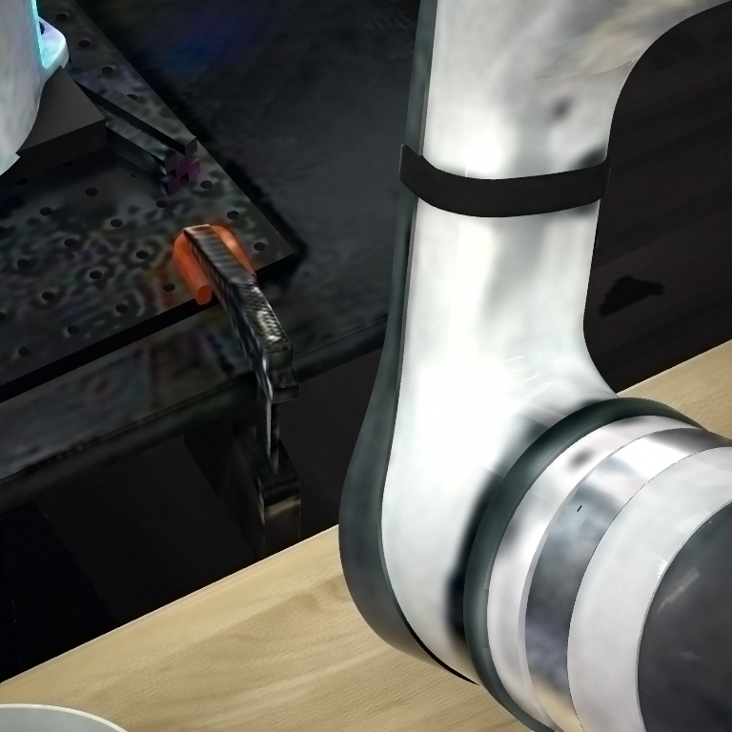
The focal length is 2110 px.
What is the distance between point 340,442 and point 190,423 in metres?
1.075

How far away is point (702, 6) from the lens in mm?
554

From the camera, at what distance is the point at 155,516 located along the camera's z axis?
195.9 cm

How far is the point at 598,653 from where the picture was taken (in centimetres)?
55.6

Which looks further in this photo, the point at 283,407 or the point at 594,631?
the point at 283,407

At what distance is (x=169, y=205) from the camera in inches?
40.04

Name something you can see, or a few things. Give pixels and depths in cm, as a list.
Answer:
- clamp (260, 472): 97.8 cm

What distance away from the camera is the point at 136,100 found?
1.068m

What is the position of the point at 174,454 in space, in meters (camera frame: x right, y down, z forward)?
(-0.182, 0.084, 2.010)

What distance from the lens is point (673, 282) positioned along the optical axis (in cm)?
219.2

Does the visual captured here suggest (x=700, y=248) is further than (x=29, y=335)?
Yes

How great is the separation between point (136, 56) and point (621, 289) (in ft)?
3.761

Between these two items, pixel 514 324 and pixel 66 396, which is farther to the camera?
pixel 66 396

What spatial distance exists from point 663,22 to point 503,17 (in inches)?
1.76

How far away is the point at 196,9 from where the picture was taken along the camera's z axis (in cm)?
113.4

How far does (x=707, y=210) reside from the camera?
2.267 meters

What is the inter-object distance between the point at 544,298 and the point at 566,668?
121mm

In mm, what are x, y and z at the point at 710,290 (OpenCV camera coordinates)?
(357, -78, 2187)
